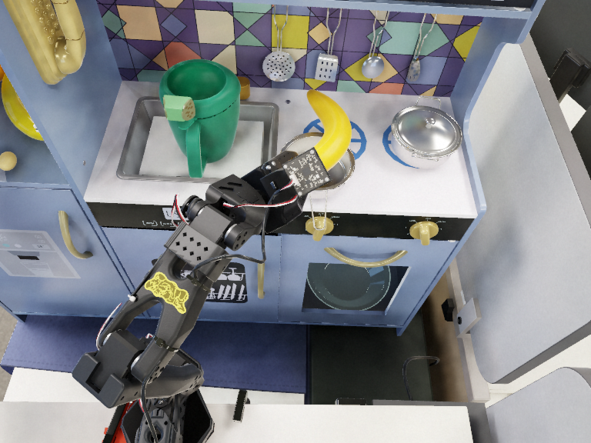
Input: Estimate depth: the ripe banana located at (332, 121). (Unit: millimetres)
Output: 582 mm
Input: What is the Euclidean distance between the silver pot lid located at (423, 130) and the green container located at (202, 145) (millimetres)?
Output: 300 mm
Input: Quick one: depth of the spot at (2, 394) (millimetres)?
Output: 1588 mm
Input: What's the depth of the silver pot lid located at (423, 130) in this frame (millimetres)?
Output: 644 mm
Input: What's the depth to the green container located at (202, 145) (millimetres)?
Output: 611 mm
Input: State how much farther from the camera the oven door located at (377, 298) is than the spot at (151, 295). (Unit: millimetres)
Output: 460 mm
